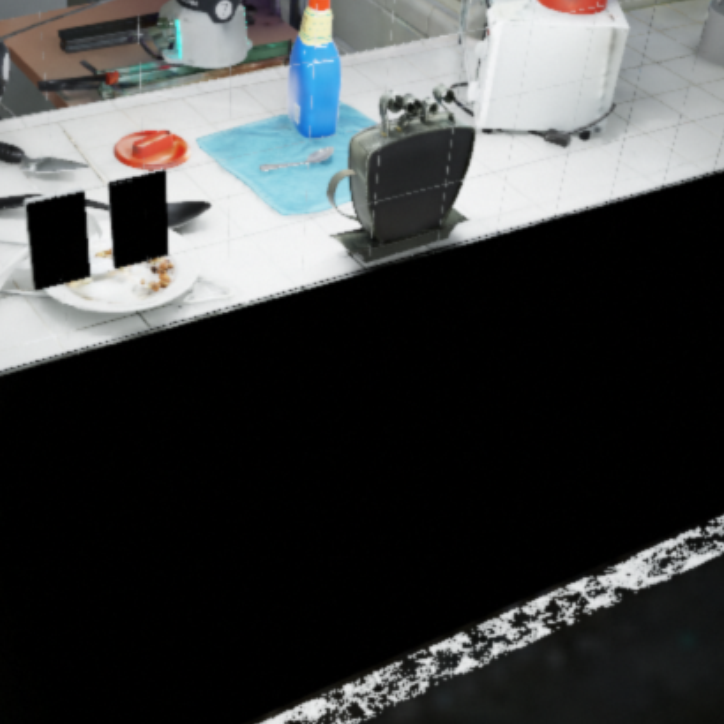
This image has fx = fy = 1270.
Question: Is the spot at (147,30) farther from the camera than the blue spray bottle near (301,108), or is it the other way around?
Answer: The spot at (147,30)

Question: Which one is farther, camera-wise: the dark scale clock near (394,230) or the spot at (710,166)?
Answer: The spot at (710,166)

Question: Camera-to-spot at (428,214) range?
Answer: 1.81m

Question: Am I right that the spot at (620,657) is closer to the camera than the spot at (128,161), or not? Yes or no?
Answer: No

